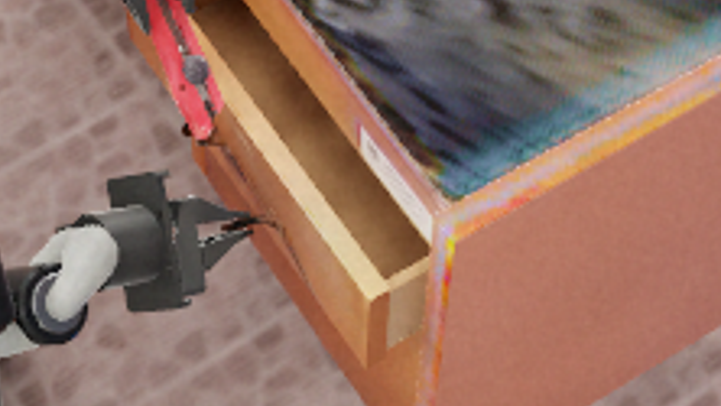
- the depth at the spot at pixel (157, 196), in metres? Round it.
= 1.4
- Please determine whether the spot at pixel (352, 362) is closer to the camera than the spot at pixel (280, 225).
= no
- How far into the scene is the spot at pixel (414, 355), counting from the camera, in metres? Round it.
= 1.6
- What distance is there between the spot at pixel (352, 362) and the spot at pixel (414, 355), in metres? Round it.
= 0.2
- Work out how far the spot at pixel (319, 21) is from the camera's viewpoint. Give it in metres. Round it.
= 1.4
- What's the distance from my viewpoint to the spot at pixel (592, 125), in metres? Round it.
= 1.4
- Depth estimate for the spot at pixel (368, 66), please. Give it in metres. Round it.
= 1.4
